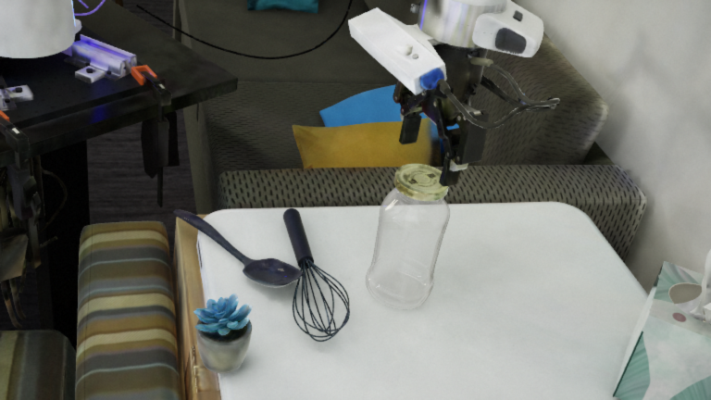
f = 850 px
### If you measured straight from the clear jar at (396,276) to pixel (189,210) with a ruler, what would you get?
About 1.4 m.

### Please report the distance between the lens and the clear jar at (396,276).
About 1.1 m.

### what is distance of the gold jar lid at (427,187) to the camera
About 1.0 m.

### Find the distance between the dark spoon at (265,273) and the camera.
About 1.1 m.

